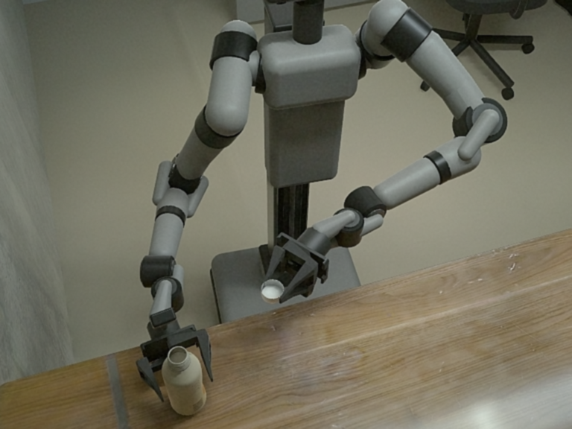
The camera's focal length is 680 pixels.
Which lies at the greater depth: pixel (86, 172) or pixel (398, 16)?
Pixel (86, 172).

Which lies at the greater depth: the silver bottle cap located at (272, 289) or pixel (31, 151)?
Pixel (31, 151).

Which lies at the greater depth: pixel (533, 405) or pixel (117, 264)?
Pixel (117, 264).

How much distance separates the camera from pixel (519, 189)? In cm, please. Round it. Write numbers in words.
Two hundred seventy-four centimetres.

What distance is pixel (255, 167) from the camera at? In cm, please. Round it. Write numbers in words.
Two hundred eighty centimetres.

